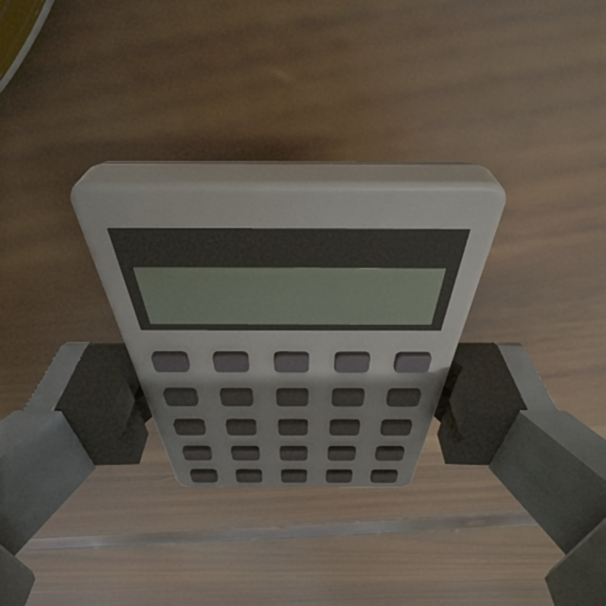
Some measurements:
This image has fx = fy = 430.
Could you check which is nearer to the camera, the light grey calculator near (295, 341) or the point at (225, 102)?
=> light grey calculator near (295, 341)
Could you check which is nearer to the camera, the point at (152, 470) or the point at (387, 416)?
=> point at (387, 416)
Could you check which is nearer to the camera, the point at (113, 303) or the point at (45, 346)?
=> point at (113, 303)
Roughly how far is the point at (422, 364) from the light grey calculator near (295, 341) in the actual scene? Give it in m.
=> 0.023
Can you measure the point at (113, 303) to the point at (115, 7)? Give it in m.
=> 0.063
